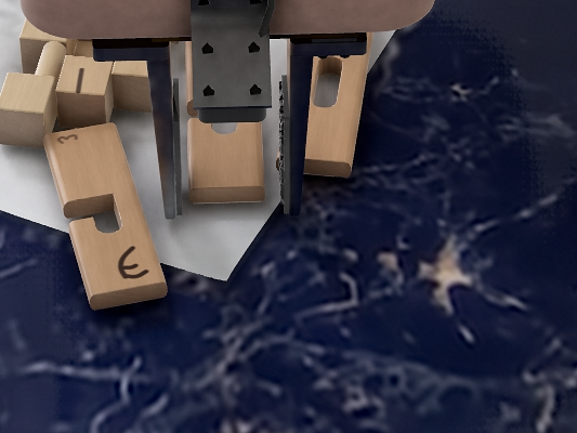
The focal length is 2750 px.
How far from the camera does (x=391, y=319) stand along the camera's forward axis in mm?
1014

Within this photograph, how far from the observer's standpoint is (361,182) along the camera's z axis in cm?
106.7

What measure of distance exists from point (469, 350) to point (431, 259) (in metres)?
0.048

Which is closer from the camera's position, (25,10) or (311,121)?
(25,10)

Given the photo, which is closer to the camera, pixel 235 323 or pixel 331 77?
pixel 235 323

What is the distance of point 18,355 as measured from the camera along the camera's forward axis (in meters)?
1.001

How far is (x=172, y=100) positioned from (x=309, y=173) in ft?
0.220

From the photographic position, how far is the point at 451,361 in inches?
39.32

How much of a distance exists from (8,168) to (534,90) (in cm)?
21.3

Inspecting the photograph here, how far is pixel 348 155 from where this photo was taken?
106.1cm

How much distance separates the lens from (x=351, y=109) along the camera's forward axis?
107.9cm

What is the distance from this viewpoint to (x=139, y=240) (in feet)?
3.369

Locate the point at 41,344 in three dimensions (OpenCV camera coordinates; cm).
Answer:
(-9.0, 4.7, 100.5)

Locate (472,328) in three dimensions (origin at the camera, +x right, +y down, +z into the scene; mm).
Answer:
(68, 41, 1010)

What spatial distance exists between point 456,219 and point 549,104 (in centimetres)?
7.7

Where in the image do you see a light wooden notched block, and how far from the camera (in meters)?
(80, 163), 1.057 meters

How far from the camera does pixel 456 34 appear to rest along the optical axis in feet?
3.708
